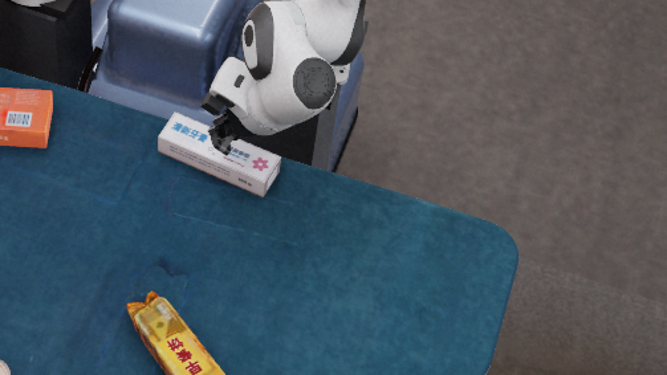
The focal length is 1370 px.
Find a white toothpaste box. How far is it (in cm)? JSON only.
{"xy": [248, 174], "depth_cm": 217.4}
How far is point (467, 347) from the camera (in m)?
2.033
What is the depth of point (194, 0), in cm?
243.4
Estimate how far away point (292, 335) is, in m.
2.031
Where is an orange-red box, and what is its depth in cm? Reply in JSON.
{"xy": [1, 105], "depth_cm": 223.6}
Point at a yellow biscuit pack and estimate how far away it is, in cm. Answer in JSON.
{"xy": [182, 357], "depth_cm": 195.1}
